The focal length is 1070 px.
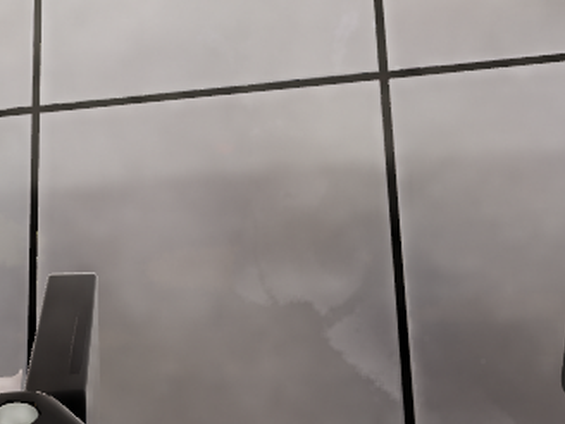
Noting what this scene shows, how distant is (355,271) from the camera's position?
0.570m

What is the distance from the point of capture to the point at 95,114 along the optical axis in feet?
2.006

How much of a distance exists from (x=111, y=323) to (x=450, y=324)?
7.10 inches

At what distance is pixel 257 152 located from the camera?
59.2 centimetres

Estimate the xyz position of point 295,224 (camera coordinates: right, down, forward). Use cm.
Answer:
(0.7, 0.7, 58.0)

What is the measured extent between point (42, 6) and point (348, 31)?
186mm

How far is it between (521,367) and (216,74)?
8.95 inches

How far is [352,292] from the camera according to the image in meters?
0.567

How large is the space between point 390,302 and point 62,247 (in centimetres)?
18.4

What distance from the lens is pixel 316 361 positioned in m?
0.562

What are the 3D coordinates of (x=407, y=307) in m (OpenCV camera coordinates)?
(0.064, 0.049, 0.562)

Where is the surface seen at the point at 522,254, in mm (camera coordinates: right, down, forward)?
(122, 21, 560)

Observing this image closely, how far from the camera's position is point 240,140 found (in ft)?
1.953

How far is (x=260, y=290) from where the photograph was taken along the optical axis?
1.884 feet

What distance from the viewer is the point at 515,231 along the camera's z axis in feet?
1.847

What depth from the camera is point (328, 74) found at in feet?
1.958
